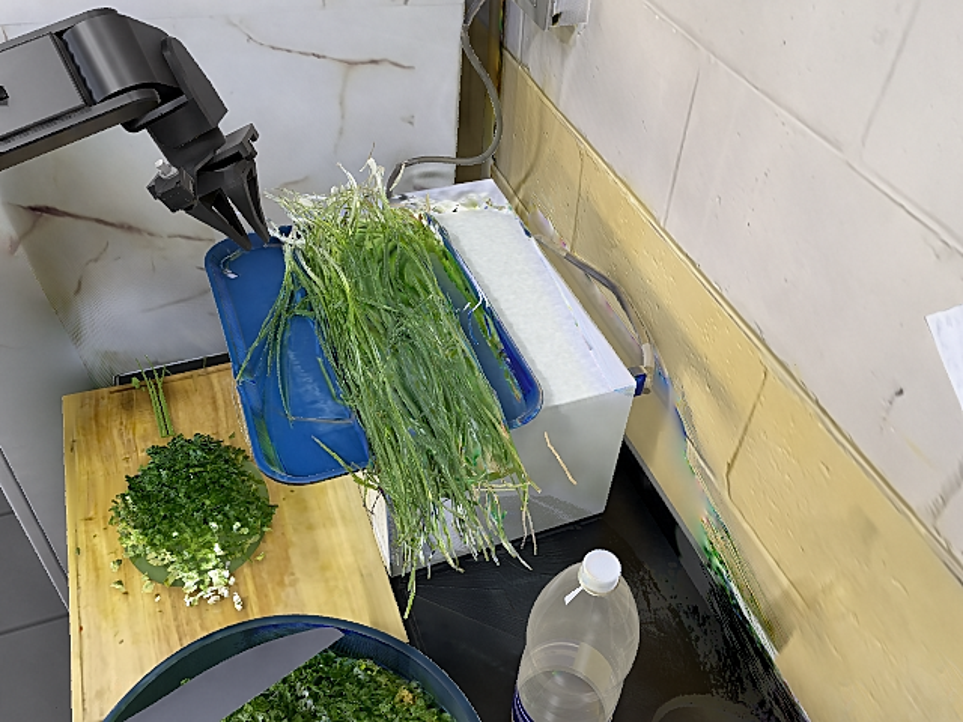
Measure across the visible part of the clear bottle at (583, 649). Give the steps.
Physical span: about 9.2 cm
Endpoints: (526, 638), (634, 659)
Span in pixels = sqrt((634 - 526)^2 + (659 - 638)^2) = 110 px
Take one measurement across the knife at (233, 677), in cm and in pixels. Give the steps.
Physical span: about 3.8 cm
Endpoints: (224, 661), (248, 702)
Span in pixels = sqrt((248 - 224)^2 + (702 - 661)^2) = 48 px
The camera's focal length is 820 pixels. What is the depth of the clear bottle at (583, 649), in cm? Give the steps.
Distance = focal length * physical span / span in pixels = 820 * 9.2 / 110 = 68.6 cm
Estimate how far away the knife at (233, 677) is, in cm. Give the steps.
Distance = focal length * physical span / span in pixels = 820 * 3.8 / 48 = 64.9 cm
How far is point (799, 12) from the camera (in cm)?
63.0
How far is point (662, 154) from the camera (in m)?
0.858
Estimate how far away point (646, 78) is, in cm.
85.5
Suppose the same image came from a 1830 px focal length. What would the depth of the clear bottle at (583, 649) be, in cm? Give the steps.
Distance = focal length * physical span / span in pixels = 1830 * 9.2 / 110 = 153.1 cm
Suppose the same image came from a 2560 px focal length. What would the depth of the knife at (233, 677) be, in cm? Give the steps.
Distance = focal length * physical span / span in pixels = 2560 * 3.8 / 48 = 202.7 cm
